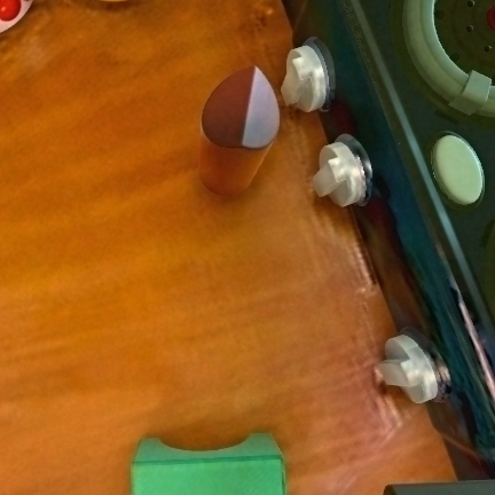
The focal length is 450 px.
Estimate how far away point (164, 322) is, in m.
0.215
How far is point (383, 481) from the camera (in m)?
0.210
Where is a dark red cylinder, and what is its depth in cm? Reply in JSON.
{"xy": [243, 144], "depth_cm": 14.5}
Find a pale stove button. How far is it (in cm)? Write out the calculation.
Location: (468, 185)
Opposite edges: (441, 137), (473, 201)
Size in the image = √((473 − 441)² + (201 − 137)²) = 72 px
True size ≈ 2.9 cm
Distance = focal length × true size / size in the image = 450 × 2.9 / 72 = 18.1 cm
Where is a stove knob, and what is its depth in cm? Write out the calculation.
Location: (311, 87)
Opposite edges: (300, 107), (312, 49)
Size in the image = √((312 − 300)² + (107 − 49)²) = 59 px
True size ≈ 2.8 cm
Distance = focal length × true size / size in the image = 450 × 2.8 / 59 = 21.4 cm
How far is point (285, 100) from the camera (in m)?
0.221
